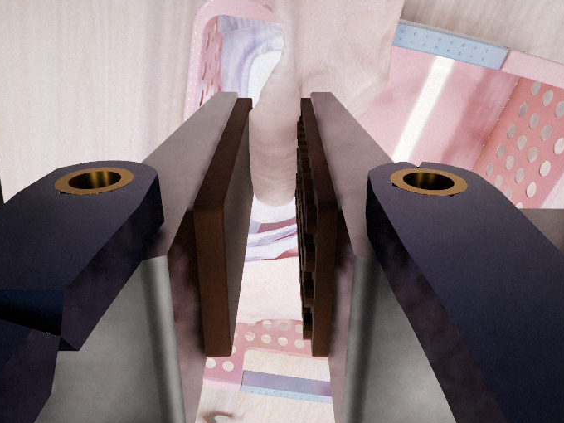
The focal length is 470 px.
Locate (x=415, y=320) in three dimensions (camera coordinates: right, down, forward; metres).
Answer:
(0.008, 0.006, 0.027)

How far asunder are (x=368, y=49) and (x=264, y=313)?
1.016 feet

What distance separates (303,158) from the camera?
2.55 inches

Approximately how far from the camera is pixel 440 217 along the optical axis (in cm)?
3.2

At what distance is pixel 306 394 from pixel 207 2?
0.999 feet

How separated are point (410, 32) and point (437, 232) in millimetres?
208

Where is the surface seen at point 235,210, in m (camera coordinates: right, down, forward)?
(-0.006, 0.000, 0.060)

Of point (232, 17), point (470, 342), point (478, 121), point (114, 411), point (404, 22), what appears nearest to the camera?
point (470, 342)

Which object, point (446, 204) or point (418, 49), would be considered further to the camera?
point (418, 49)

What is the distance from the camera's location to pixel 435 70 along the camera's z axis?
1.003ft

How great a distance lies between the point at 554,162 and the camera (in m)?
0.265

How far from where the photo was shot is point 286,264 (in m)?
0.396

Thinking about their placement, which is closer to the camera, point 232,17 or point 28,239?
point 28,239

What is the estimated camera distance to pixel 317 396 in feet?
1.273

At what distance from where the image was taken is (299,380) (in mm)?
394

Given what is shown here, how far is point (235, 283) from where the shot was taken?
0.061 metres

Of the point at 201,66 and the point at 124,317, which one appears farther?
the point at 201,66

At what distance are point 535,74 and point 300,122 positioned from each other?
0.624 feet

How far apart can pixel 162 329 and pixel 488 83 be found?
12.66 inches

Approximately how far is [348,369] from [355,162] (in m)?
0.025

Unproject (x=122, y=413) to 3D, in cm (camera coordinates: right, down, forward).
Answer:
(-1.4, 1.8, 4.2)

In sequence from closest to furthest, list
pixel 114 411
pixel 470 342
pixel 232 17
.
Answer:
pixel 470 342
pixel 114 411
pixel 232 17

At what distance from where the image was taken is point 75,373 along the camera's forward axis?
40 millimetres
